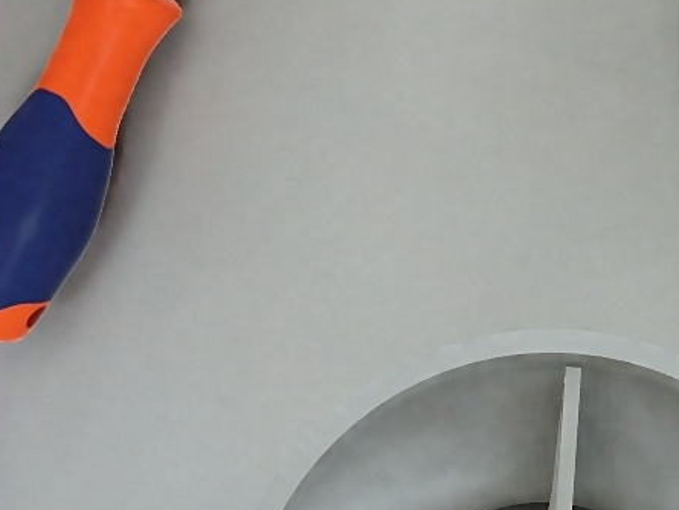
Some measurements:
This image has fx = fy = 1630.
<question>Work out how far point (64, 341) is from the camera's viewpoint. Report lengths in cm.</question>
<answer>46.7 centimetres.</answer>
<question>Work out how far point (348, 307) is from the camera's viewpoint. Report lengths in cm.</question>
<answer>40.6 centimetres.</answer>
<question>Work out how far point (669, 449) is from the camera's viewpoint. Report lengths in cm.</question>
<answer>13.0 centimetres.</answer>
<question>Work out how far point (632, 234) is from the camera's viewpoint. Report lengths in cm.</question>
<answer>35.8 centimetres.</answer>
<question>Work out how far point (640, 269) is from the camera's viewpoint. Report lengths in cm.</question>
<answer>35.7 centimetres.</answer>
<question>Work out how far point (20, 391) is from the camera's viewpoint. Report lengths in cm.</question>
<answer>47.7 centimetres.</answer>
